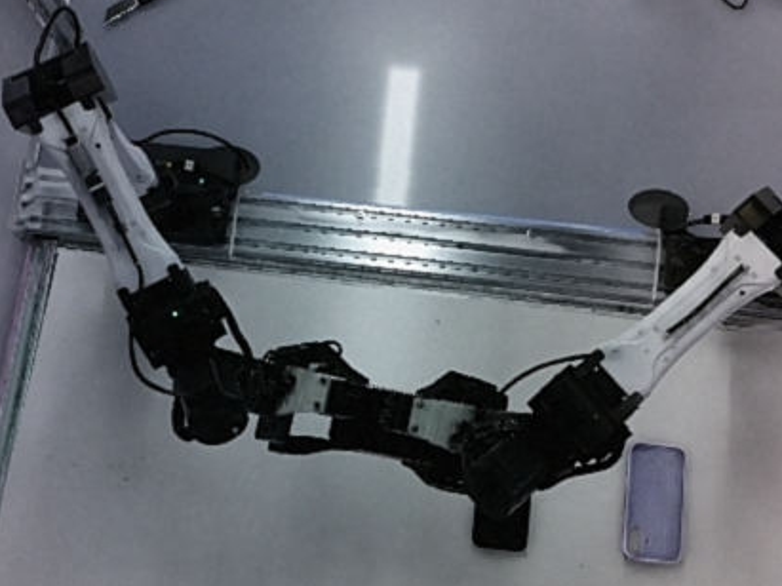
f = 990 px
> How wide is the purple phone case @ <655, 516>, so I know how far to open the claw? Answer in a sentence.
The purple phone case @ <655, 516> is approximately 0.08 meters in width.
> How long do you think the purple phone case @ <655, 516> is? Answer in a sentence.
The longest measurement of the purple phone case @ <655, 516> is around 0.15 meters.
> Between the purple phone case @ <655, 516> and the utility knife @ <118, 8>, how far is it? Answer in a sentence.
Between the utility knife @ <118, 8> and the purple phone case @ <655, 516>, the distance is 1.04 meters.
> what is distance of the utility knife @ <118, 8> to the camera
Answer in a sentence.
The camera's distance to the utility knife @ <118, 8> comes out to 1.45 meters.
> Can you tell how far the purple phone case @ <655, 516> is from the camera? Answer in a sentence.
The camera's distance to the purple phone case @ <655, 516> comes out to 1.29 meters.
